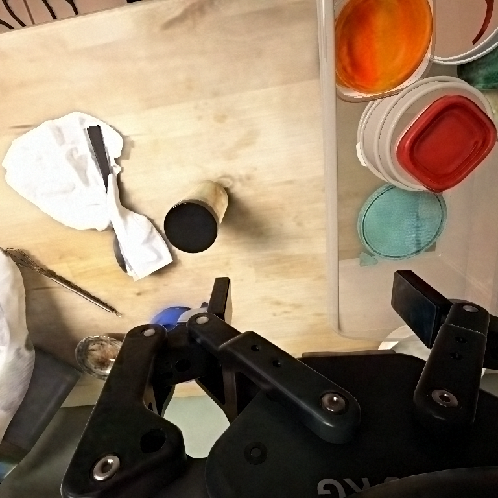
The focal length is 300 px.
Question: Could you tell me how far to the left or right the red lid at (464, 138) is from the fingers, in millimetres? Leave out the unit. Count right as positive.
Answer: 145

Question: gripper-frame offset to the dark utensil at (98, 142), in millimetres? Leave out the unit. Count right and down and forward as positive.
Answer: (-206, -72, 207)

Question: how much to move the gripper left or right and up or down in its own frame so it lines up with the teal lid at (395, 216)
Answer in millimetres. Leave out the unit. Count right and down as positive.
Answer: (140, 11)

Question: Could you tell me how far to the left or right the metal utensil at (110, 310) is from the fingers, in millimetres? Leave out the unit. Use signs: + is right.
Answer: -238

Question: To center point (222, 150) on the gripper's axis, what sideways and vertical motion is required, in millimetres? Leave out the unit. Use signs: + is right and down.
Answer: (-65, -64)

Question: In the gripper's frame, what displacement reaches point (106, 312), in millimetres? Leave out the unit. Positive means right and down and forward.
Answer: (-248, 168, 234)

